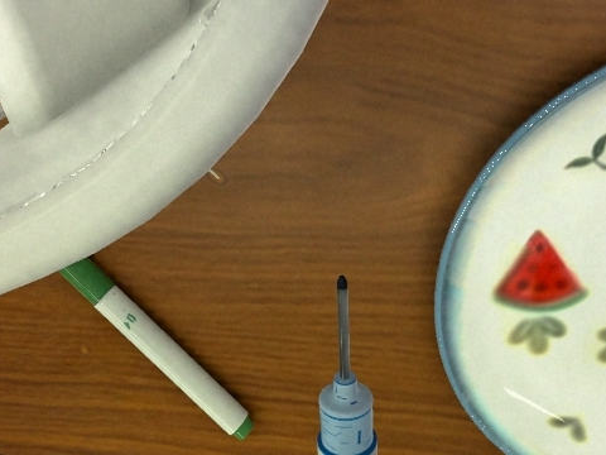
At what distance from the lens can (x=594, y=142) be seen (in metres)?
0.24

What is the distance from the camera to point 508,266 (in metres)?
0.27

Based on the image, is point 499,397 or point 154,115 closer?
point 154,115

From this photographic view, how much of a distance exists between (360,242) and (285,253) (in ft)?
0.11

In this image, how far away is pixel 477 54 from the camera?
0.799 feet

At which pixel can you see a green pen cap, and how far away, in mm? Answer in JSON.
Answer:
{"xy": [82, 277], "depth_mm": 290}

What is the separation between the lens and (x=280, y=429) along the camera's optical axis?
1.067 feet

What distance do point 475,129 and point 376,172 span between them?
4.1 centimetres

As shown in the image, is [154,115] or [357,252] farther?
[357,252]

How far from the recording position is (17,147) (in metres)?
0.15

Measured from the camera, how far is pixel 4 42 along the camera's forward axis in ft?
0.50

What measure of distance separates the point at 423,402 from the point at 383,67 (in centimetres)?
15.5

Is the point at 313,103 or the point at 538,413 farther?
the point at 538,413

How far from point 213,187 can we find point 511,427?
0.541 ft

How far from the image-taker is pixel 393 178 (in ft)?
0.88

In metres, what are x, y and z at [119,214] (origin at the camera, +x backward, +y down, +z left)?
(-0.100, -0.002, 0.027)

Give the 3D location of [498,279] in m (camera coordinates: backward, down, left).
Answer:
(-0.270, 0.021, -0.079)

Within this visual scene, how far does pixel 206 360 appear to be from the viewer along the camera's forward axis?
1.030 ft
